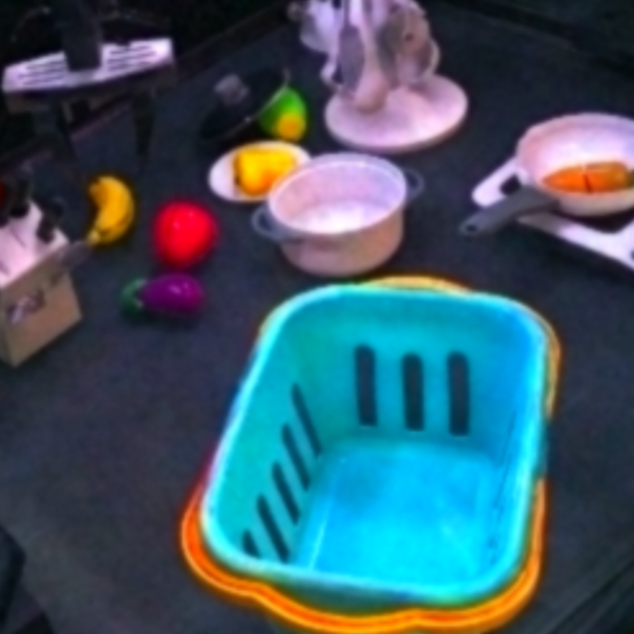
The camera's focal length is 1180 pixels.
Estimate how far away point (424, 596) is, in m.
0.597
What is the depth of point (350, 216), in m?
1.059
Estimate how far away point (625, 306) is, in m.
0.910
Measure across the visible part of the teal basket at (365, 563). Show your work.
Physical size ≈ 18.7 cm
Edges: (216, 444), (543, 498)
Size in pixels = √((543 − 216)² + (498 − 444)²) = 331 px
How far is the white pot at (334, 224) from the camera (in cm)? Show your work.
Physical size ≈ 12.1 cm
Edges: (277, 179), (400, 241)
Size in pixels = √((400 − 277)² + (241 − 179)²) = 138 px
Depth = focal length × physical size / size in pixels = 1180 × 12.1 / 138 = 103.5 cm
